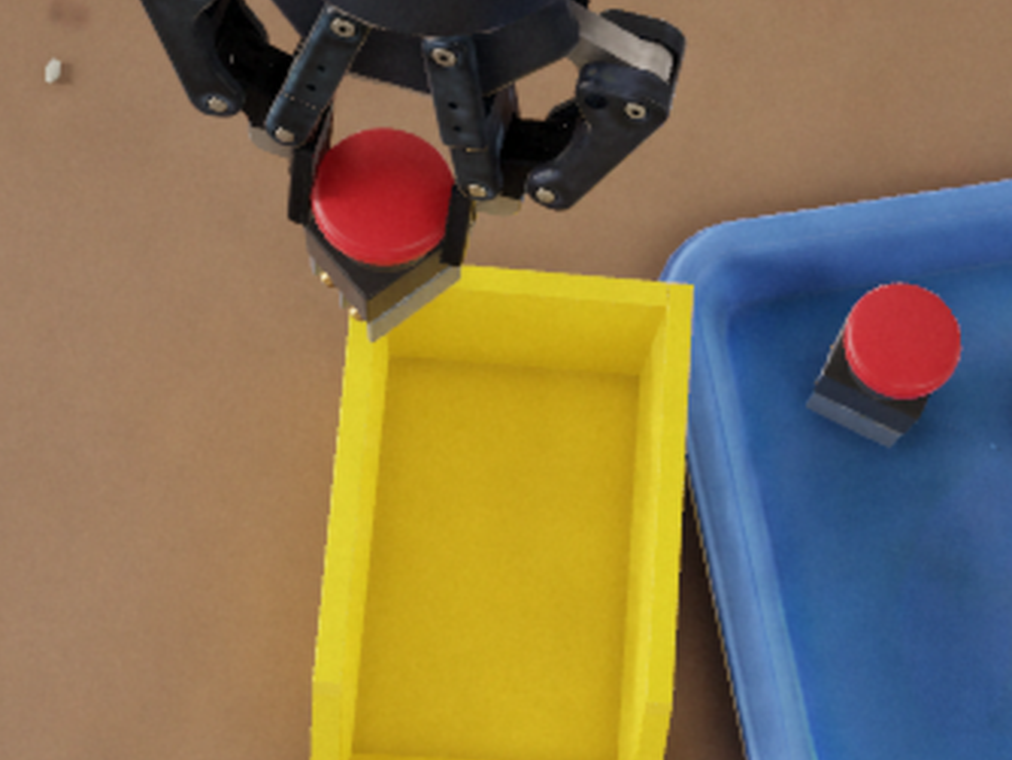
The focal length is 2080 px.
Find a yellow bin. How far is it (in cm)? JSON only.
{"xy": [534, 407], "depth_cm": 74.8}
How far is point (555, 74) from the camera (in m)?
0.790
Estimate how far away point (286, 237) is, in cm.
75.6
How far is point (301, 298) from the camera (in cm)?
75.1
